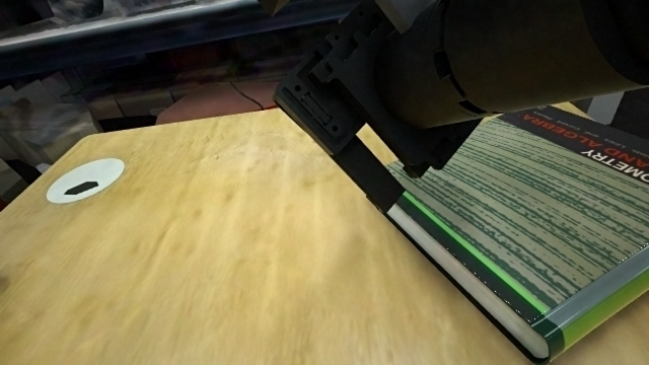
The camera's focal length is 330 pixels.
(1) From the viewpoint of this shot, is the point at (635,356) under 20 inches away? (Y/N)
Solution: Y.
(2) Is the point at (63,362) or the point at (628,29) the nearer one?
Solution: The point at (628,29).
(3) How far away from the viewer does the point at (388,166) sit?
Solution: 13.1 inches.
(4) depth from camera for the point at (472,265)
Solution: 9.1 inches.
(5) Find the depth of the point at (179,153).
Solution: 18.8 inches.
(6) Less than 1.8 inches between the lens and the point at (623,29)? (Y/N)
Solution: N.
